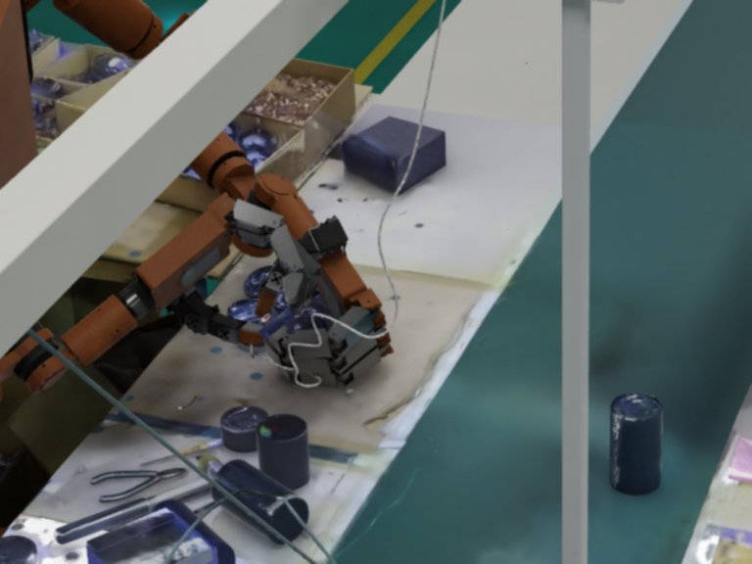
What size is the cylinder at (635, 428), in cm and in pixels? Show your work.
Actual span: about 12.6 cm
Edges: (635, 495), (636, 392)
Apparent span = sqrt((636 - 635)^2 + (495 - 392)^2) = 103 px
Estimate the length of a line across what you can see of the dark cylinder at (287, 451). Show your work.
Actual span: about 6.5 cm
Edges: (257, 454), (309, 450)
Apparent span = sqrt((309 - 257)^2 + (454 - 450)^2) = 52 px
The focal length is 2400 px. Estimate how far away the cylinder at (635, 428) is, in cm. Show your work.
Distance from the camera = focal length * actual span / apparent span = 2400 * 12.6 / 103 = 293.6 cm
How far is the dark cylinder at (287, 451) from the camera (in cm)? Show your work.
Distance from the camera = focal length * actual span / apparent span = 2400 * 6.5 / 52 = 300.0 cm
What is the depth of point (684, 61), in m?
4.080
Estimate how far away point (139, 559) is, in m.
2.666
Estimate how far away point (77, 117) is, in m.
3.769
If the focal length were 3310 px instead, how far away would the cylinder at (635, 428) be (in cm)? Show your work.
Distance from the camera = focal length * actual span / apparent span = 3310 * 12.6 / 103 = 404.9 cm
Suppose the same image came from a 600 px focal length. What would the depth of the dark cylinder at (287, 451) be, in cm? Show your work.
Distance from the camera = focal length * actual span / apparent span = 600 * 6.5 / 52 = 75.0 cm
